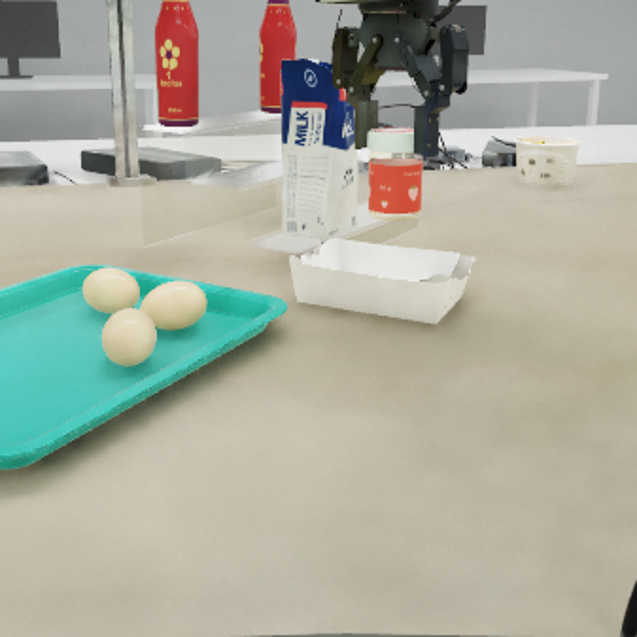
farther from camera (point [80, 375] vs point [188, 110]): Point [188, 110].
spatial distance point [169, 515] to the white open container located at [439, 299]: 360 millimetres.
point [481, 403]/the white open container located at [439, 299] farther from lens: The white open container located at [439, 299].
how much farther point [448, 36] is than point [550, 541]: 249 millimetres.
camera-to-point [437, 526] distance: 457 millimetres.
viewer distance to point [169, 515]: 462 millimetres.
